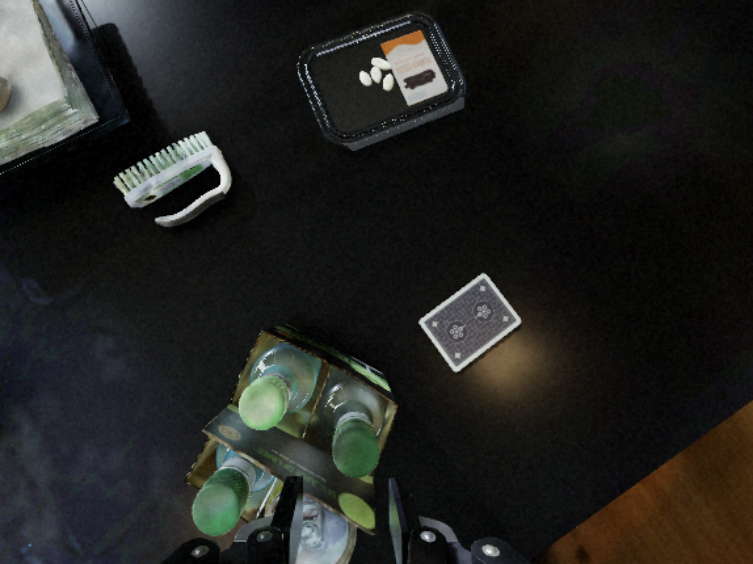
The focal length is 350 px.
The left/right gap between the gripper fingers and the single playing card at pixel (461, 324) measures 4.7 inches right.
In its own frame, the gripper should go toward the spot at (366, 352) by 0.9 inches right and 1.2 inches up.
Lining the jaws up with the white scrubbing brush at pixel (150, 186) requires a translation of 7.5 inches left and 7.6 inches up.
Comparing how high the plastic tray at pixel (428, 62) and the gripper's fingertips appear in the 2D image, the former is higher.
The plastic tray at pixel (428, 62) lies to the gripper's right.
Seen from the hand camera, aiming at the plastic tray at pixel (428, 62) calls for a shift up.
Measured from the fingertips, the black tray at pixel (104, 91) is 16.4 inches away.
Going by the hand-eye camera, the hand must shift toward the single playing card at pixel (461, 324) up.
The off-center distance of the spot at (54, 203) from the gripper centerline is 12.3 inches left.
